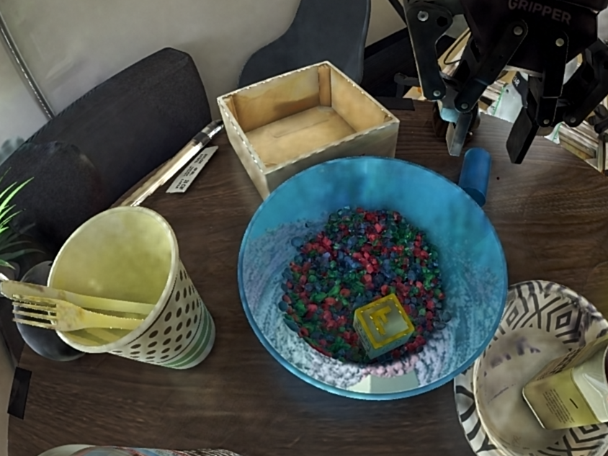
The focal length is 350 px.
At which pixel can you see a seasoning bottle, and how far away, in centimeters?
[573,387], 14.5 centimeters

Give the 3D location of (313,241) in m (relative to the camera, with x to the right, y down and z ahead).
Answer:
(0.008, 0.011, 0.280)

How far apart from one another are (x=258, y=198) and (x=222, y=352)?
0.15 meters

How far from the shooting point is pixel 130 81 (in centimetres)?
110.7

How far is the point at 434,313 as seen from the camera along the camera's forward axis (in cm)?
24.5

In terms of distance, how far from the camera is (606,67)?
12.7 centimetres

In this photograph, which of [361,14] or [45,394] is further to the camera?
[361,14]

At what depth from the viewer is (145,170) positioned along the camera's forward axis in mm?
1274

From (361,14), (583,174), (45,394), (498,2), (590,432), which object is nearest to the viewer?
(498,2)

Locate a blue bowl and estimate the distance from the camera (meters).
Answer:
(485, 280), 0.210 meters

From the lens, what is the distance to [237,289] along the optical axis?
281 mm

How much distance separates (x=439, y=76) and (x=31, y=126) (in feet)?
4.58

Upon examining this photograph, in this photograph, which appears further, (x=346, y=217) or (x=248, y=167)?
(x=248, y=167)

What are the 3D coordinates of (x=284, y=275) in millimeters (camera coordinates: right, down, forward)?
(-15, 35, 253)

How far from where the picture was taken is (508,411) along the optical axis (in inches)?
7.81

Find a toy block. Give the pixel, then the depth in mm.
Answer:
[382, 315], 213 mm

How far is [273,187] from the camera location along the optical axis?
28.2 cm

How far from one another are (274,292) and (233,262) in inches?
2.80

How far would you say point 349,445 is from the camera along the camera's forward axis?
20.5cm

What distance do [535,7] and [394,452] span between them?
0.919 ft
